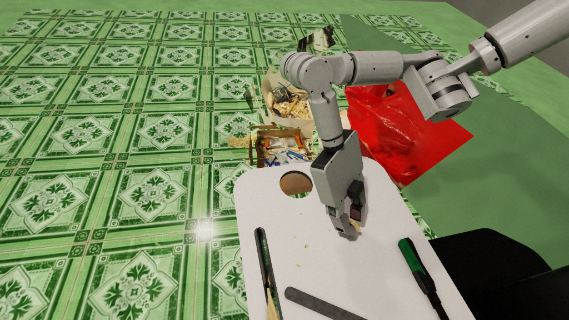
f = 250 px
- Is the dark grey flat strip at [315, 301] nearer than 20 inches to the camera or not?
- no
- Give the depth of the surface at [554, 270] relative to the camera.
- Around 23.0 inches.
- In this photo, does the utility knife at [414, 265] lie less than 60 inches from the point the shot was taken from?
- yes
